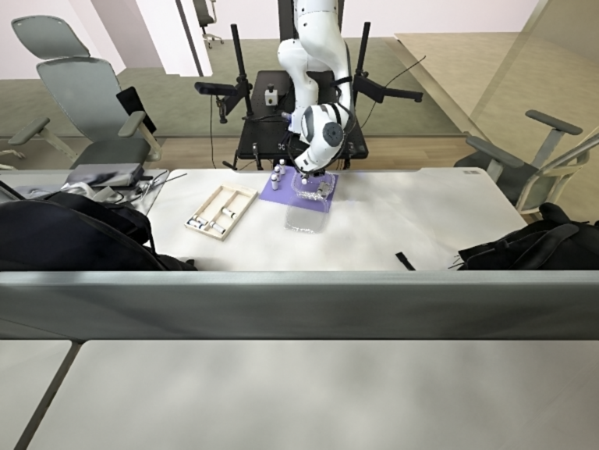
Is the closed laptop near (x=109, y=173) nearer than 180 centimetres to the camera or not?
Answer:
yes
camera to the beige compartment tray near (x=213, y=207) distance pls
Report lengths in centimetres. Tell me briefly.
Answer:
Around 98.6 centimetres.
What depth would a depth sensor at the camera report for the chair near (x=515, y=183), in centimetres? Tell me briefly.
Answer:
About 147.2 centimetres from the camera.
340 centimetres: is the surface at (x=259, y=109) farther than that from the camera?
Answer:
no
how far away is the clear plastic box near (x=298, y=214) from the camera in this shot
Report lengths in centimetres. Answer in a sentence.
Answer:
I'd say 93.0 centimetres.
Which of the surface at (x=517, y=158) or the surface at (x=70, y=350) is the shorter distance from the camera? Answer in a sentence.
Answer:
That would be the surface at (x=70, y=350).
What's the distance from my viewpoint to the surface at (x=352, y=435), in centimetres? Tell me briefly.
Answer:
53.2 centimetres.
